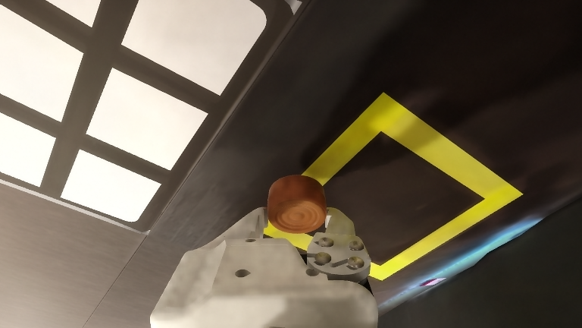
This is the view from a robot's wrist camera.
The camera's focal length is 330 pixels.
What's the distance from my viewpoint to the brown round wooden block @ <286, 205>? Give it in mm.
169 millimetres
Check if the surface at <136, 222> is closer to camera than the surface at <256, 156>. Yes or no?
no
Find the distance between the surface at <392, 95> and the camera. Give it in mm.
169 millimetres
